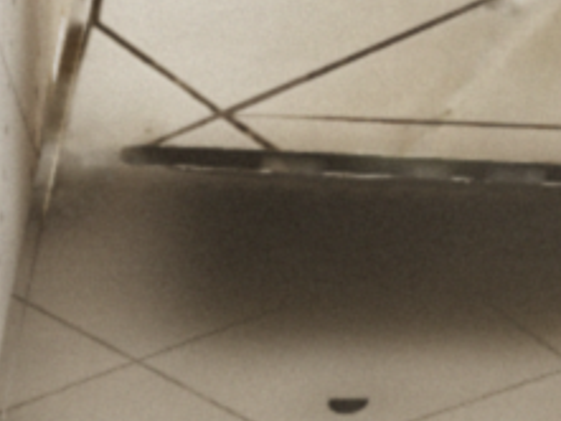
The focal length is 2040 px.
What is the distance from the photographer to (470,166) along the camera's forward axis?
5.493ft

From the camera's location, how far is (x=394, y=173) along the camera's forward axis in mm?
1674

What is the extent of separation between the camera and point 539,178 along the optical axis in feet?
5.578

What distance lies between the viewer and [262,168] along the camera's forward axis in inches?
65.03

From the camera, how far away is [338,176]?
1.671 m

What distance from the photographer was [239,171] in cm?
165.2

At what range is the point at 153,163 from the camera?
1633 millimetres
